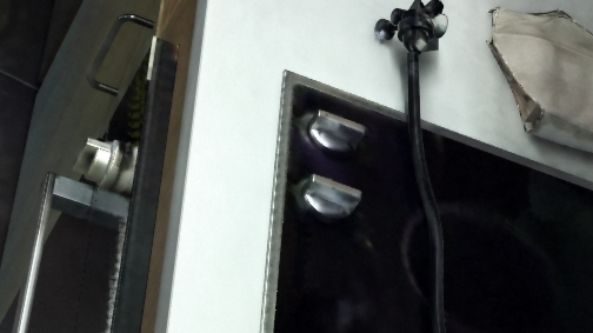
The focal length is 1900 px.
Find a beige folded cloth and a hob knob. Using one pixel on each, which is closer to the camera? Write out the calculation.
Beige folded cloth: at (581, 87), depth ≈ 168.7 cm
Hob knob: at (337, 207), depth ≈ 146.6 cm
Depths: 146.6 < 168.7
Closer to the camera: hob knob
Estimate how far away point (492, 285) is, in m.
1.502
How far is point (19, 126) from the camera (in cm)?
261.4
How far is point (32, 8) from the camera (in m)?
2.771
